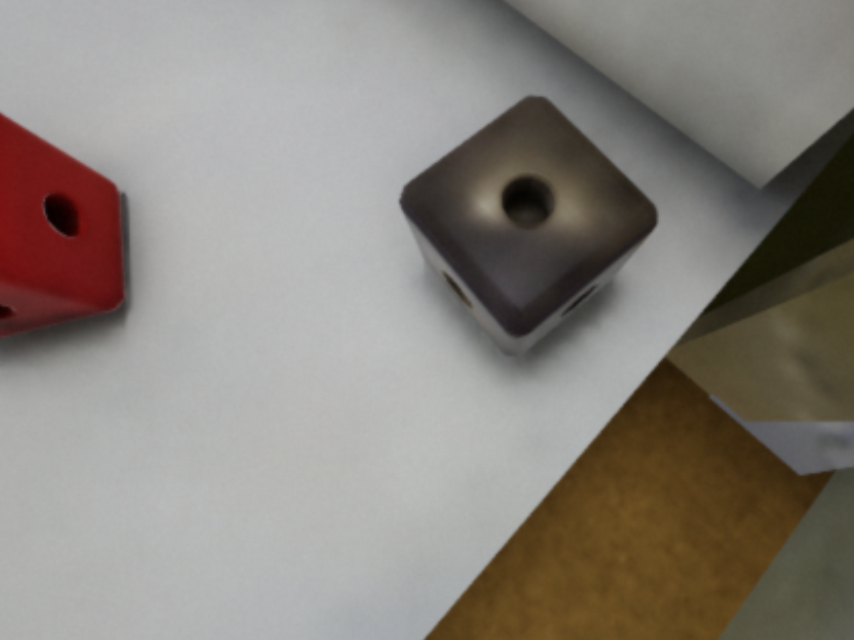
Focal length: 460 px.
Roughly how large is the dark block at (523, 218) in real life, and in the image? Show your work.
Actual size ~ 4.1 cm
Opposite edges: (444, 285), (602, 153)
Size in the image = sqrt((602 - 444)**2 + (285 - 153)**2) = 206 px
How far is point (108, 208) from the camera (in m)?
0.112
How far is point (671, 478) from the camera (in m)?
0.194
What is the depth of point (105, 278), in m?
0.106
